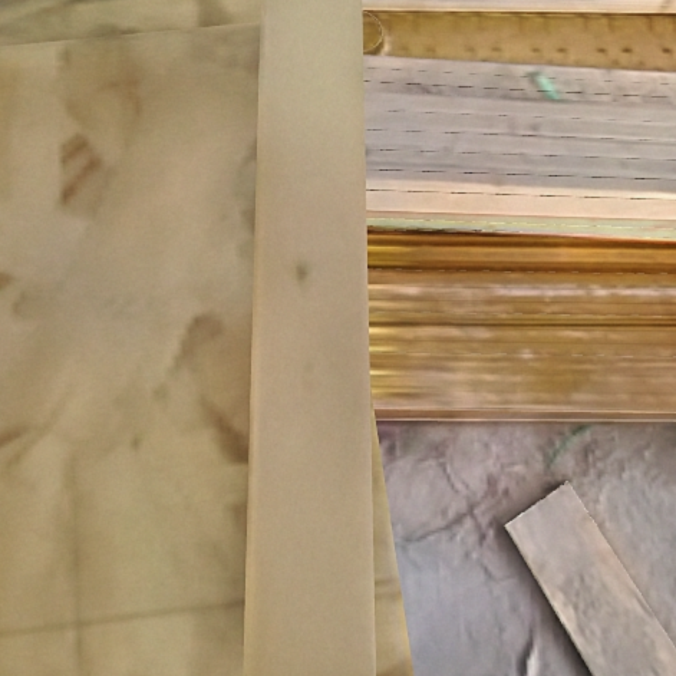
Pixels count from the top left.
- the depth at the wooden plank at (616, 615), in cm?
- 100.6 cm
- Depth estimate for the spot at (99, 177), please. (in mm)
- 271 mm
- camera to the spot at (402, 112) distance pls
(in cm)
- 107.4 cm
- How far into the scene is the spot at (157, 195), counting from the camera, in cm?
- 27.0 cm
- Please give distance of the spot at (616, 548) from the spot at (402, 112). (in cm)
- 63.0 cm
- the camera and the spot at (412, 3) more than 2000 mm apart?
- nope
